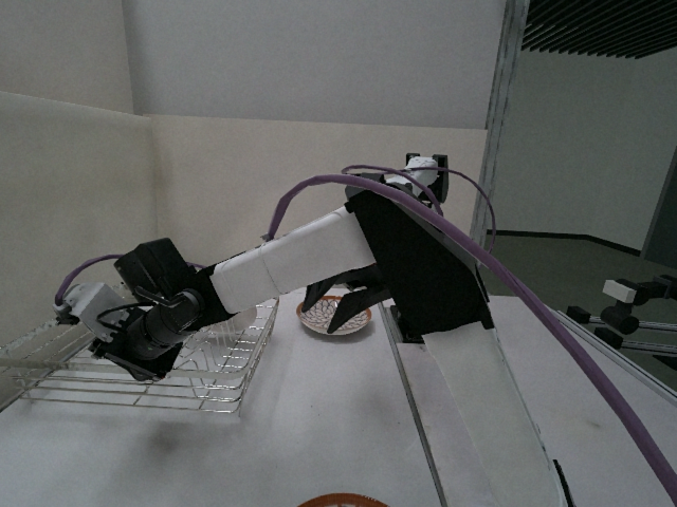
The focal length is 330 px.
- what depth is the silver wire dish rack located at column 19, row 363 at
[cm]
= 50.2
- How far do you reckon pixel column 307, row 437 is from the silver wire dish rack located at column 19, row 363, in cm?
= 45.9
- Pixel column 78, row 476 and pixel column 546, row 391: which of them is farther from the lens?
= pixel column 546, row 391
- Which object, pixel column 175, row 313 or pixel column 307, row 437, has more distance to the camera?
= pixel column 307, row 437
- Which is nearer to the camera, would you say: pixel column 504, row 123 or pixel column 190, row 470?
= pixel column 190, row 470
- Give the depth of pixel column 481, row 493 relative to the camera. [cm]
= 45.1
